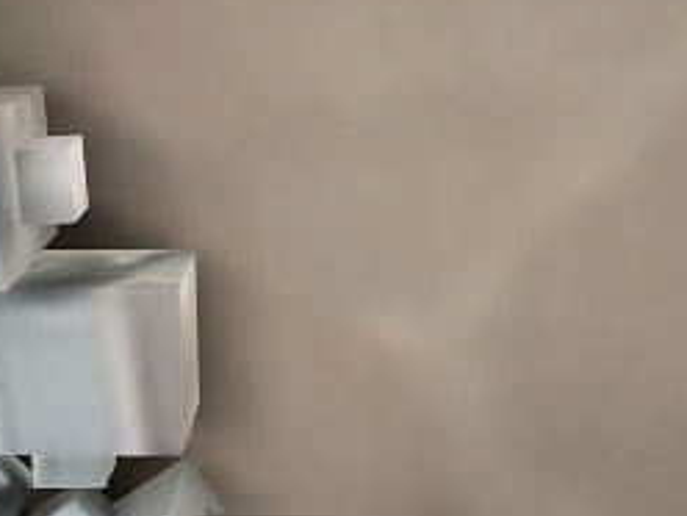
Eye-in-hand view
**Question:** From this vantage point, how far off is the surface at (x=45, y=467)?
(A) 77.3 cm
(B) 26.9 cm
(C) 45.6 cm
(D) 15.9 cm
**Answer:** D

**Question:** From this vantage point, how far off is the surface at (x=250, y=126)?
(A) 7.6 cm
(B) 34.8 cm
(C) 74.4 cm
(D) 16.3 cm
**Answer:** D

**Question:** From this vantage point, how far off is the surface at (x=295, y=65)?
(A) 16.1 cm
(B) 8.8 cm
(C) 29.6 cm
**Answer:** A

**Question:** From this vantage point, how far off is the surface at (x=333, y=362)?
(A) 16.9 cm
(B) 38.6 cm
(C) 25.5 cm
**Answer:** A

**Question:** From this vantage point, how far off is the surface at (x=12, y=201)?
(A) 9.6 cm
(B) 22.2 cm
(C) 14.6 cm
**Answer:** C

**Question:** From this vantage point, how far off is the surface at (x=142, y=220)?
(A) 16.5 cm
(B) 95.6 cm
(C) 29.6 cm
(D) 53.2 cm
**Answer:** A

